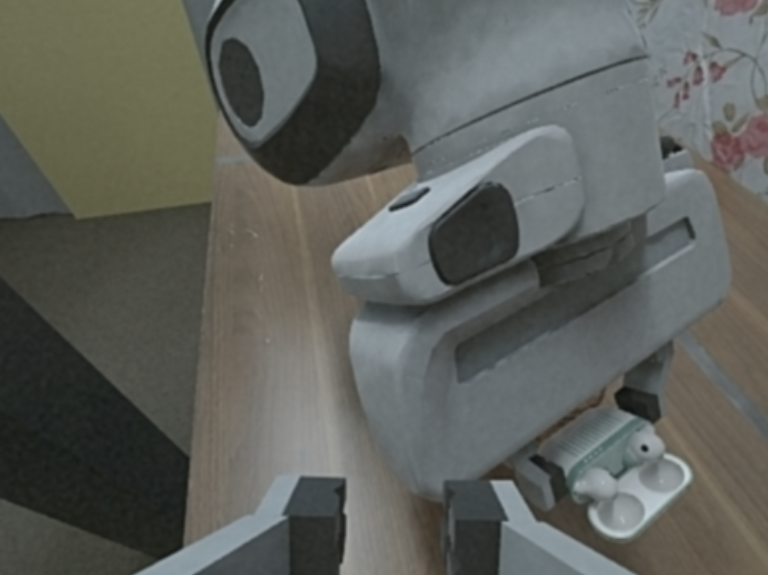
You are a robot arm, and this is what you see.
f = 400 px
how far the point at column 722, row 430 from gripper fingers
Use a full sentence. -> The gap from the gripper tips to the point at column 722, row 430 is around 37.4 cm.
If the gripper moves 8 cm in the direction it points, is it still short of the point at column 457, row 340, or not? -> No.
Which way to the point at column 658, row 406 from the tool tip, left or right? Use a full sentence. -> Compared with the jaws, the point at column 658, row 406 is off to the right.
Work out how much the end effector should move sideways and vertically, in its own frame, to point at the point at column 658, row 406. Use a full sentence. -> The alignment correction needed for the point at column 658, row 406 in the gripper's frame is 13.7 cm right and 1.6 cm down.
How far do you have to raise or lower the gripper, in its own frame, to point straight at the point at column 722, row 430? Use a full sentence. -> The TCP, moving up or down in the gripper frame to center on the point at column 722, row 430, needs to go 7.7 cm down.
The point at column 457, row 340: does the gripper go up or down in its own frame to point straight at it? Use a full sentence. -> In the gripper frame, pointing straight at the point at column 457, row 340 requires the gripper to move up.
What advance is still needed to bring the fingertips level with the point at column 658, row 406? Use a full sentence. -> The gripper's remaining advance to be level with the point at column 658, row 406 is 11.7 cm.
